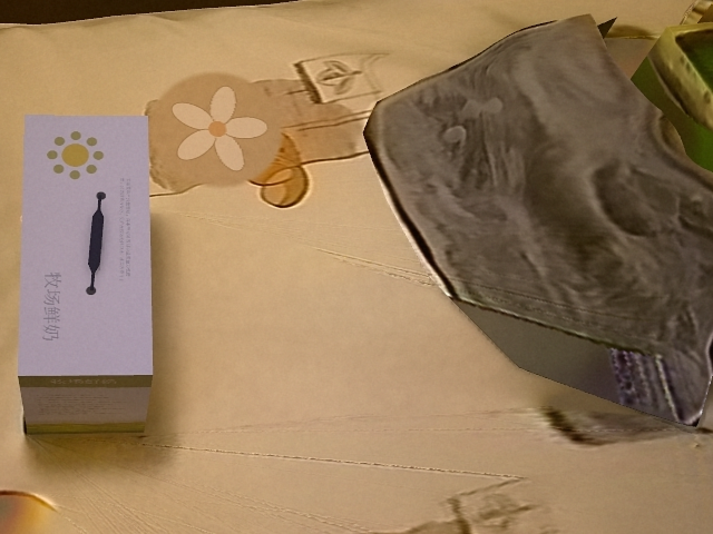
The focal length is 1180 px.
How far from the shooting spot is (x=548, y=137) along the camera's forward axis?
1.440 metres

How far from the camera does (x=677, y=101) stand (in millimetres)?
1458

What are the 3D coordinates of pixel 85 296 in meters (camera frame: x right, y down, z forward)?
(-0.253, 0.028, 1.096)

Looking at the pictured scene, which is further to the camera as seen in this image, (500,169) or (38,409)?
(500,169)

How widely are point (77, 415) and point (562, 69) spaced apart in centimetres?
72.6

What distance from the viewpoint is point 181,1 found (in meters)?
2.179

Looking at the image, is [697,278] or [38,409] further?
[697,278]

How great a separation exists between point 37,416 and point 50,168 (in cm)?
24.8

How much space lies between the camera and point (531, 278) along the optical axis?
55.84 inches

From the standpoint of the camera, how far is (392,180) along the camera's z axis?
1445 mm

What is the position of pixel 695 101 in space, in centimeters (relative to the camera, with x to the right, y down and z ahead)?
(41.0, -20.0, 142.2)

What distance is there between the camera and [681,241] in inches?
56.06

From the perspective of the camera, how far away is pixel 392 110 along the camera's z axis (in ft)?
4.892

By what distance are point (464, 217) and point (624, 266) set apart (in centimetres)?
20.5

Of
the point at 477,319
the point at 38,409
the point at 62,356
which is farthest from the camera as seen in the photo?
the point at 477,319

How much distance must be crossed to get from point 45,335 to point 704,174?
0.773m

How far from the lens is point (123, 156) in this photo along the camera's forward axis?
1163mm
